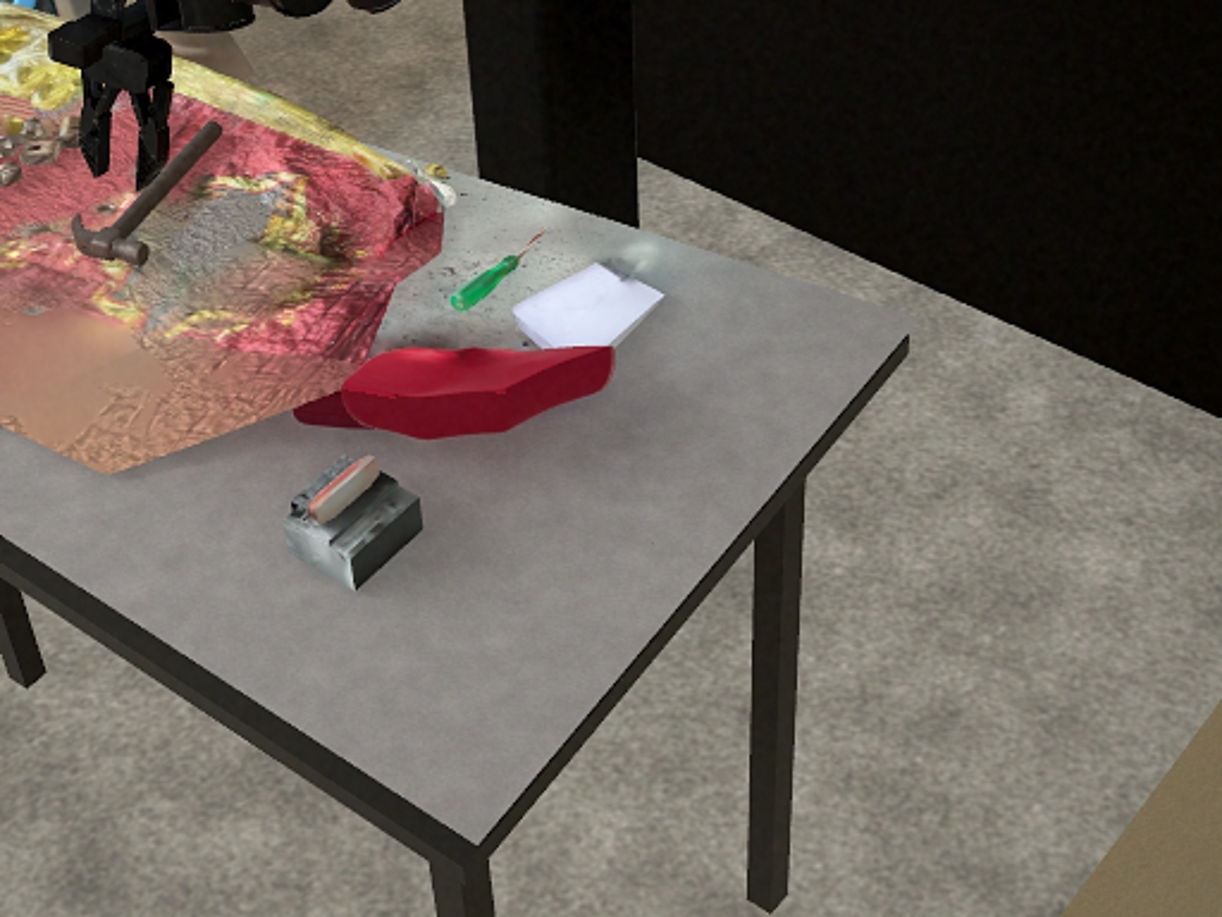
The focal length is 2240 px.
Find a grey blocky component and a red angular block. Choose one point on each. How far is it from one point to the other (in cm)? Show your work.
Grey blocky component: pixel (340, 538), depth ≈ 214.5 cm
Red angular block: pixel (507, 380), depth ≈ 224.2 cm
Offset in the image plane ≈ 21.9 cm
Depth offset = 224.2 - 214.5 = 9.7 cm
Total distance = sqrt(offset in the image plane^2 + depth offset^2) = sqrt(21.9^2 + 9.7^2) = 24.0 cm
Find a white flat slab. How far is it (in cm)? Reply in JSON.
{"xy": [612, 297], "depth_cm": 243.4}
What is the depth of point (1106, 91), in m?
3.421
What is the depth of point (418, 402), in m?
2.240
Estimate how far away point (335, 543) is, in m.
2.140
